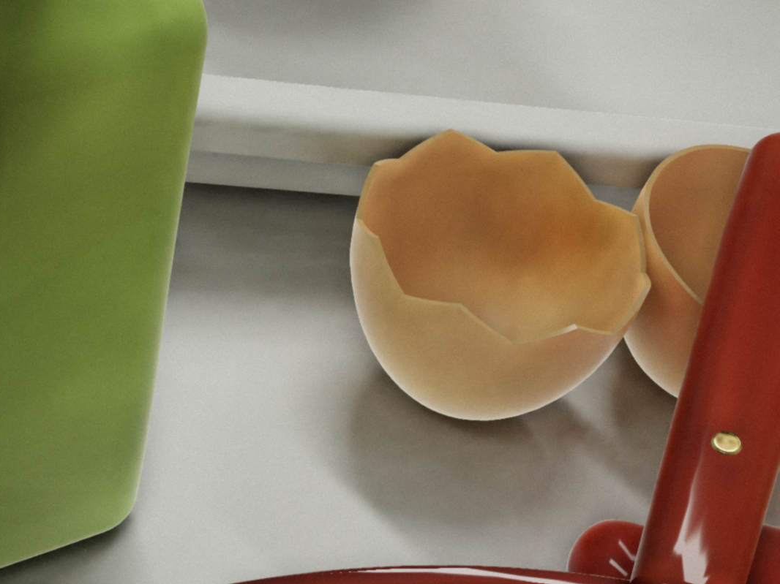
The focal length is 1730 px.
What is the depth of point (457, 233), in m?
0.276
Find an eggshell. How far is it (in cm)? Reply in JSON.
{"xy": [445, 252], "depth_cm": 27.6}
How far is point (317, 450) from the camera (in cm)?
25.7
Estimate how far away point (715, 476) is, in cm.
21.3
